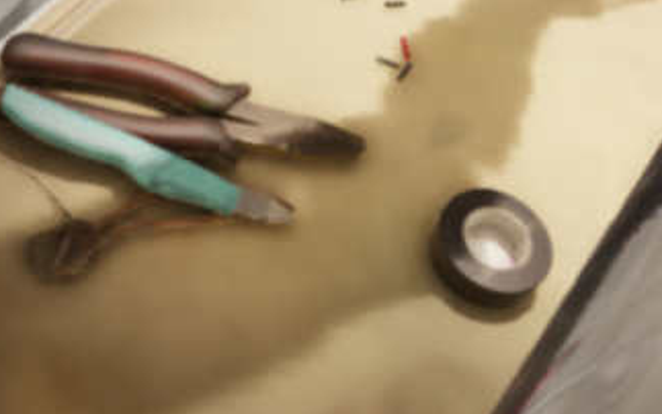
[request] The large dark red handled pliers @ (x=251, y=126) is how far from the camera? Tell me briefly.
[reply] About 76.2 centimeters.
[request] camera distance: the spot at (x=652, y=201) less than the black tape roll @ (x=480, y=224)?
[reply] No
[request] Is the spot at (x=15, y=11) out past 300 centimeters from the camera?
[reply] No
[request] From the camera, how far is the spot at (x=646, y=236)? Tell me briefly.
[reply] Roughly 97.7 centimeters.
